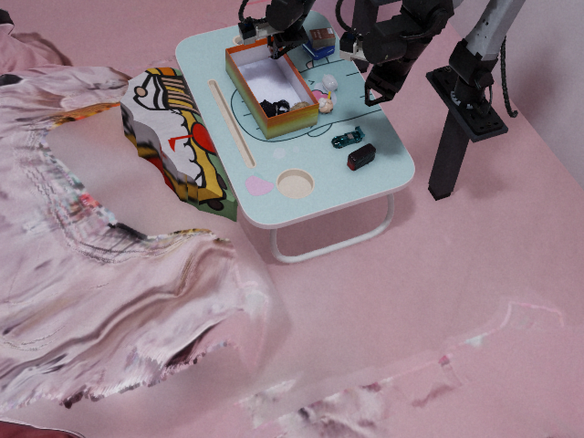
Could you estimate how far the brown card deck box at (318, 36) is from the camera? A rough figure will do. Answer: 2.1 metres
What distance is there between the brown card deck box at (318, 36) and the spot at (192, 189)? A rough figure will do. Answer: 0.5 metres
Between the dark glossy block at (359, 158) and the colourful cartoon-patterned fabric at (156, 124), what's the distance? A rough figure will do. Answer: 0.4 metres
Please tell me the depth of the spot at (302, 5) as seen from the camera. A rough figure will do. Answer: 1.8 metres
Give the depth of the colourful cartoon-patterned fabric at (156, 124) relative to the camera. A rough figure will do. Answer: 1.9 metres
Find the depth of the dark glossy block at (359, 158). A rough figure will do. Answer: 1.9 metres
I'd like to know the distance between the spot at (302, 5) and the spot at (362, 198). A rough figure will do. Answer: 0.4 metres
